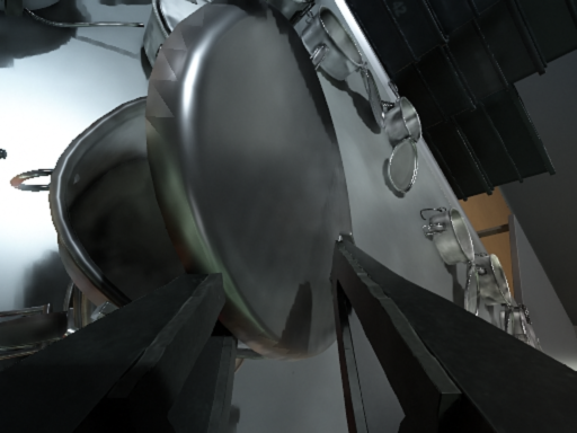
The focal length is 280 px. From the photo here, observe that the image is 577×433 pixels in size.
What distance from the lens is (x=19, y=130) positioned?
269mm

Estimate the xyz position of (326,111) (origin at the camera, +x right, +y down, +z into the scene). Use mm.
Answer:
(18, -51, 137)

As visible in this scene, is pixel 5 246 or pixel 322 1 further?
pixel 322 1

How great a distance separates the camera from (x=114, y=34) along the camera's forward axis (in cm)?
36.5

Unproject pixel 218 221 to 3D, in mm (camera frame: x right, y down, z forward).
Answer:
(-16, 1, 65)

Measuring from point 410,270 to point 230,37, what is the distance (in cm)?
69.0

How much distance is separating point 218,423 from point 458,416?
0.06m

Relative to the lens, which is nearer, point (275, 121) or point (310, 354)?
point (275, 121)

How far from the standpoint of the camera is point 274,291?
8.6cm

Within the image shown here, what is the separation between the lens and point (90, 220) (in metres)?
0.16

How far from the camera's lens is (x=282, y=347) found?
9.4cm

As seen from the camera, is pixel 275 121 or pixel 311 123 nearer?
pixel 275 121

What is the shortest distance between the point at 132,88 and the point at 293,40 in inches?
13.14

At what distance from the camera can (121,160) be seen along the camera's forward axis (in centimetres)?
17.7

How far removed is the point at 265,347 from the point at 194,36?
87mm

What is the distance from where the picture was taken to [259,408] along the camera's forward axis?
328 millimetres

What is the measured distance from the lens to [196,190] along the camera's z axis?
0.197ft
